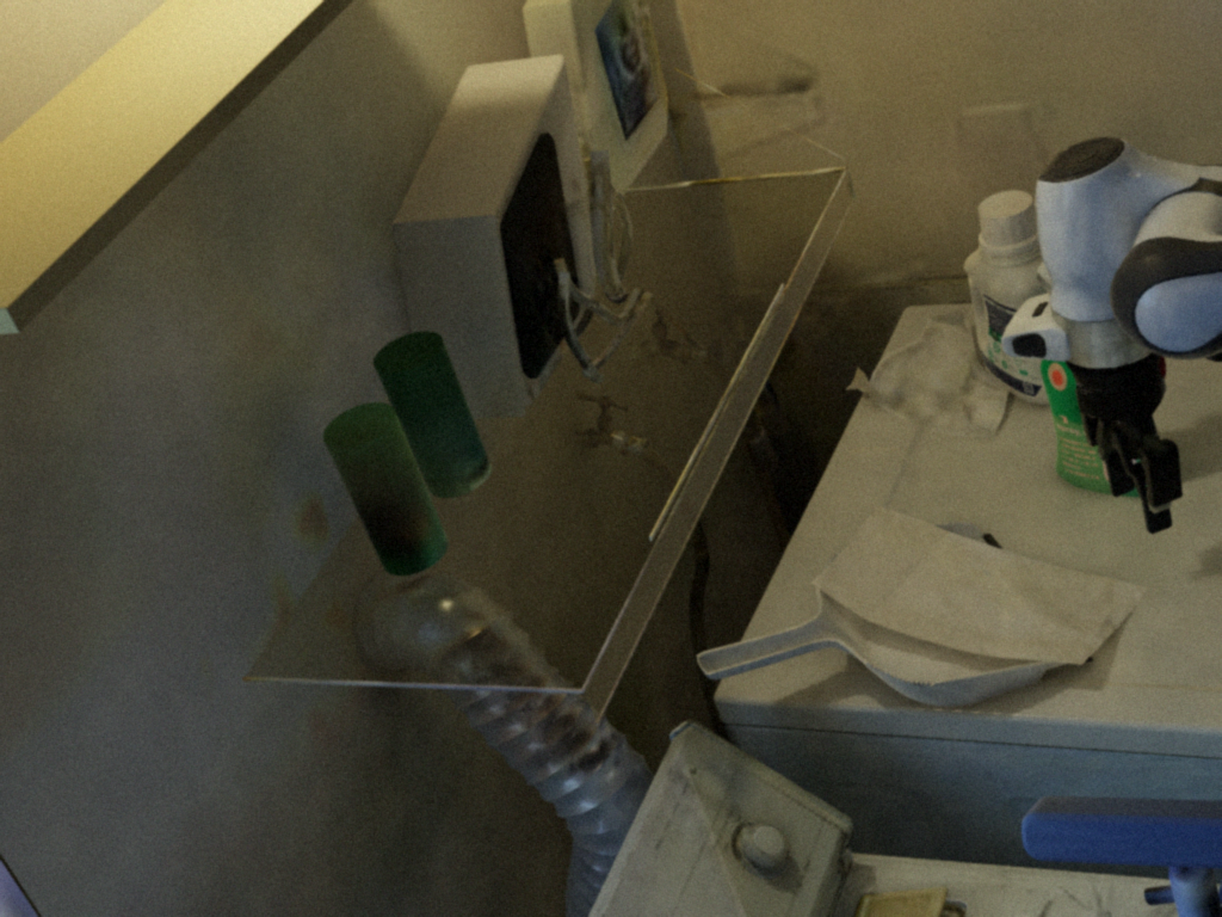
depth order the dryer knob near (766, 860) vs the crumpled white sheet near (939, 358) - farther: the crumpled white sheet
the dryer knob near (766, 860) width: 0.05 m
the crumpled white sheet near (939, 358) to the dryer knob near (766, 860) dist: 0.74 m
